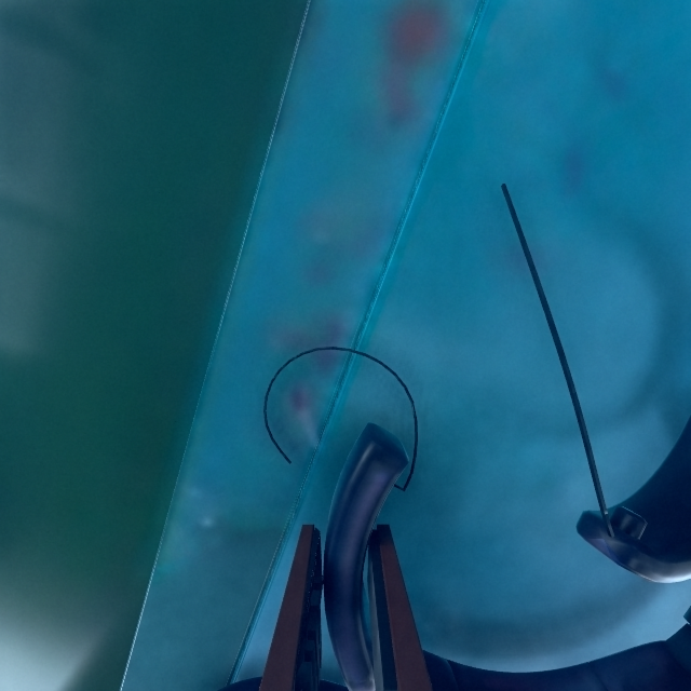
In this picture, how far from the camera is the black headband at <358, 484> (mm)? roughly 77 mm
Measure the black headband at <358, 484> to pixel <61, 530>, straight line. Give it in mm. roughly 154 mm
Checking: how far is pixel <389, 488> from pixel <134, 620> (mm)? roughly 163 mm
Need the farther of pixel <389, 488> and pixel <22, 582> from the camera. pixel <22, 582>
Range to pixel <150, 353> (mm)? roughly 104 mm
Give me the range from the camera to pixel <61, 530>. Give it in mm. roughly 120 mm
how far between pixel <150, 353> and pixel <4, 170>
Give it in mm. roughly 84 mm
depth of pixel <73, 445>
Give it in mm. roughly 112 mm
